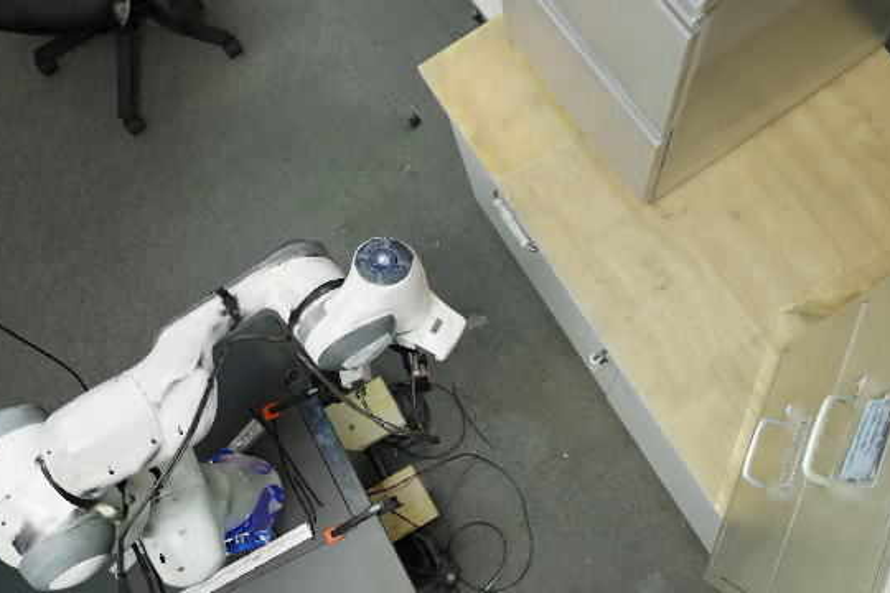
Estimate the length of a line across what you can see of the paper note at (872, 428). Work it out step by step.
True size ~ 7.4 cm
Edge pixels: (853, 477), (884, 400)
Size in pixels = sqrt((884 - 853)**2 + (477 - 400)**2) = 83 px
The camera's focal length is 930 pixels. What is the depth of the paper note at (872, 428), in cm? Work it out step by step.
Depth = focal length * true size / size in pixels = 930 * 7.4 / 83 = 82.9 cm
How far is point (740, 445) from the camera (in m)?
1.429
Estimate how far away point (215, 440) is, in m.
1.740
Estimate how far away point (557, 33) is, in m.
1.308
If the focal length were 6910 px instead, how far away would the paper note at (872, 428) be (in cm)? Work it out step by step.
Depth = focal length * true size / size in pixels = 6910 * 7.4 / 83 = 616.1 cm
